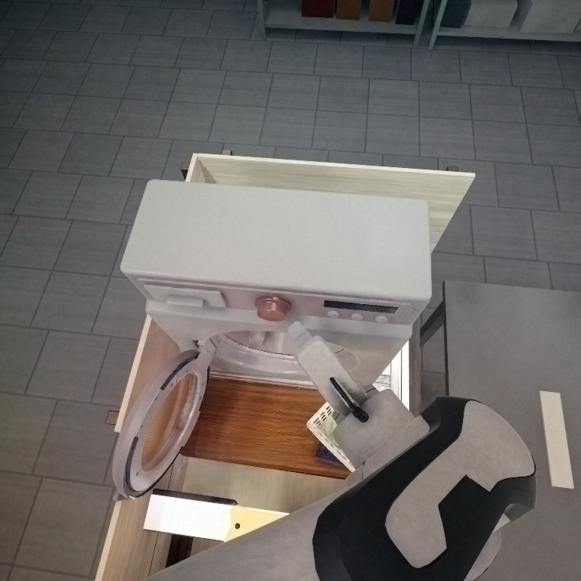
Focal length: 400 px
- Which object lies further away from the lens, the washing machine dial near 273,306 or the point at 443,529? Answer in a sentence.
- The washing machine dial near 273,306 is more distant.
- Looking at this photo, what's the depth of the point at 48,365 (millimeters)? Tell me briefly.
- Roughly 1838 millimeters from the viewpoint.
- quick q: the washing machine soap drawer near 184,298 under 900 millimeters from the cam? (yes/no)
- yes
